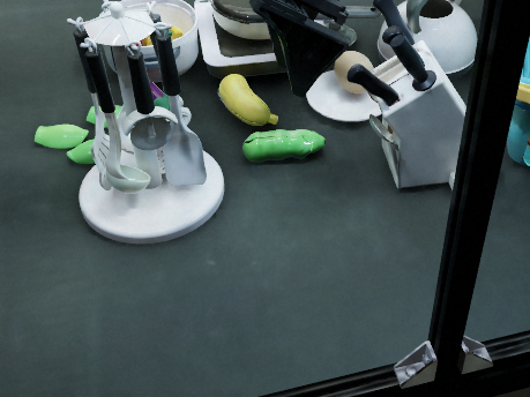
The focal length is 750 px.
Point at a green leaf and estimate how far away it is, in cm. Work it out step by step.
Position in the image: (56, 137)
Edges: (34, 136), (86, 136)
Apparent size = 86 - 34 = 52 px
Actual size ~ 5.3 cm
Depth = focal length * actual size / apparent size = 750 * 5.3 / 52 = 76.4 cm
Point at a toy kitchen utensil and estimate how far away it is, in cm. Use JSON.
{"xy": [149, 137], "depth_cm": 66.6}
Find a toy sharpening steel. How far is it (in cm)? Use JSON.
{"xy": [427, 81], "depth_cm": 68.3}
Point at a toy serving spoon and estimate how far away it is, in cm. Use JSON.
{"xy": [132, 177], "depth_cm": 71.8}
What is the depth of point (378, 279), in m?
0.685
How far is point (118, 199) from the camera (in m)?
0.725
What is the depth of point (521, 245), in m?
0.724
